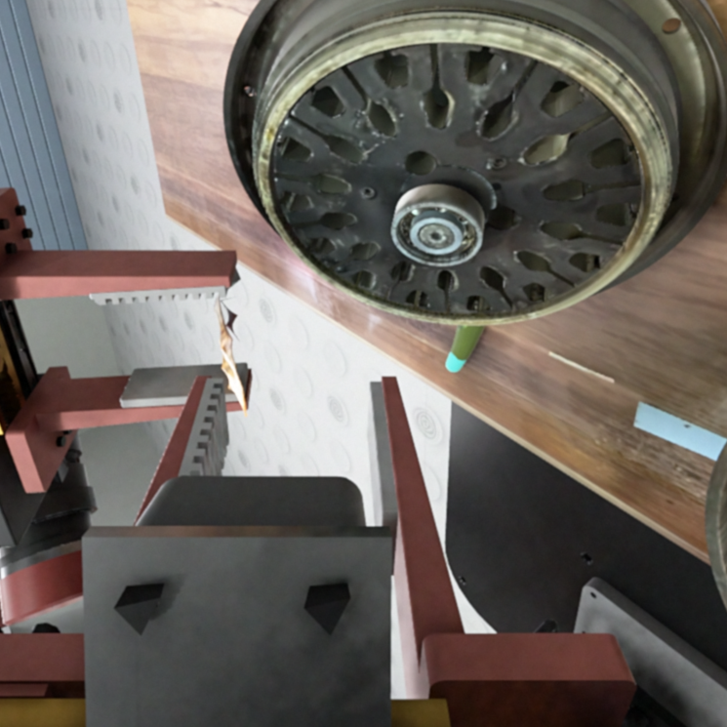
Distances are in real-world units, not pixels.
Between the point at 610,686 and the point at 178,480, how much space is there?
0.06 meters

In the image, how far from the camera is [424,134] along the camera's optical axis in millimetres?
209

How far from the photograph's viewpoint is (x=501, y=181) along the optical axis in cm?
22.2

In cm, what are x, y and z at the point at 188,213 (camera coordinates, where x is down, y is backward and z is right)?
(-19.2, -71.4, -22.1)

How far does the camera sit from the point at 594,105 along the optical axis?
18.7cm

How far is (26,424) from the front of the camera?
0.19 m

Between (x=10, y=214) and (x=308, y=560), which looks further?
(x=10, y=214)

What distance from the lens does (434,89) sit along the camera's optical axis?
24.7 cm

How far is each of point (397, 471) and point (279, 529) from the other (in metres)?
0.07

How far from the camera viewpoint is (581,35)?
17.3 centimetres

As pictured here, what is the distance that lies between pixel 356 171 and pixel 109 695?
20.5 centimetres

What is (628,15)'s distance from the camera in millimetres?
188

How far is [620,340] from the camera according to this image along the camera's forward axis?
32.1 cm

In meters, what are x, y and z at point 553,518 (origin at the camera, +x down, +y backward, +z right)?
(0.150, -0.653, 0.192)

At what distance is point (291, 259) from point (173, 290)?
0.39m

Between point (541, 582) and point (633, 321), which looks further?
point (541, 582)

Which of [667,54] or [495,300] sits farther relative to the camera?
[495,300]
